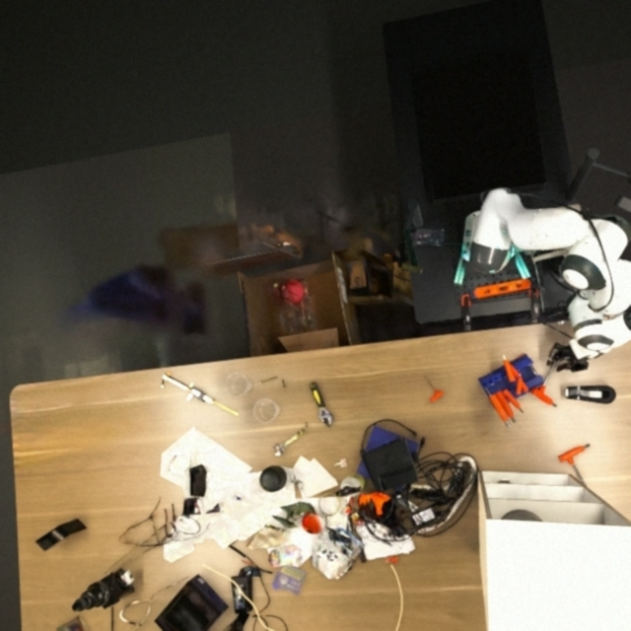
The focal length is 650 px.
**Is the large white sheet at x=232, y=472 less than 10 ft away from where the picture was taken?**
yes

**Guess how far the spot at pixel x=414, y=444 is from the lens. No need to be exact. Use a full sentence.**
The distance from the camera to the spot at pixel x=414, y=444 is 8 ft.

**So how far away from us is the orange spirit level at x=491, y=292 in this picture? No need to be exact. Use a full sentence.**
Relative to the camera, the orange spirit level at x=491, y=292 sits at a depth of 7 ft.

